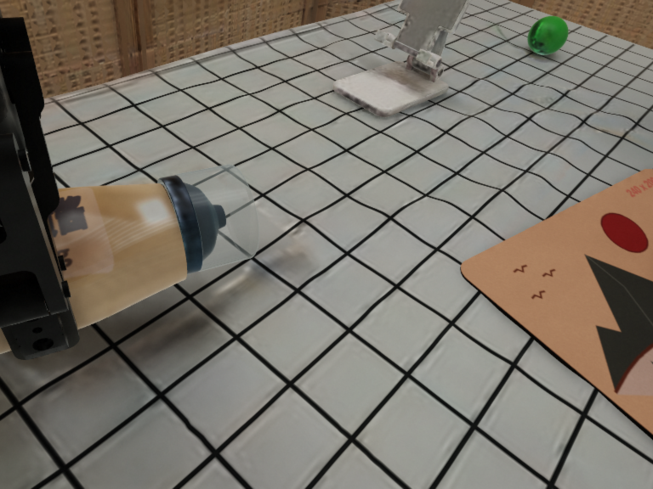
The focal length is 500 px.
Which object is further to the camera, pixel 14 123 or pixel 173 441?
pixel 173 441

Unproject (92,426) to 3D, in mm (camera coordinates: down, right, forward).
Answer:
(79, -101, 211)

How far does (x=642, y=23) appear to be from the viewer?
118.1cm

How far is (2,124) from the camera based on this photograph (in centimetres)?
12.1

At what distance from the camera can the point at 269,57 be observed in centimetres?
51.7

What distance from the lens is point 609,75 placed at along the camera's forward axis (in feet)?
2.05

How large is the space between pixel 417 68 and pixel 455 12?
0.247 feet

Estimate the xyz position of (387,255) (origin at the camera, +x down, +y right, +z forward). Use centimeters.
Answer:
(0.7, 3.8, 32.0)

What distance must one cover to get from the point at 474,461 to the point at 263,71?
39.8 centimetres

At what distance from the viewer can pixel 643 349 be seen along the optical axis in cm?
29.3

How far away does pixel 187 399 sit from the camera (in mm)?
226

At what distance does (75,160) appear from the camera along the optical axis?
1.117 ft

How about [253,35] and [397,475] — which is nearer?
[397,475]

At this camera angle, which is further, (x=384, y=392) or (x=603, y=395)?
(x=603, y=395)

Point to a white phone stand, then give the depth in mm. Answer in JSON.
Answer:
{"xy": [380, 98], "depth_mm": 470}

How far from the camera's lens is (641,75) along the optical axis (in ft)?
2.10

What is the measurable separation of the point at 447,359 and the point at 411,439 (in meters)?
0.05

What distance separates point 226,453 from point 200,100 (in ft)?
1.02
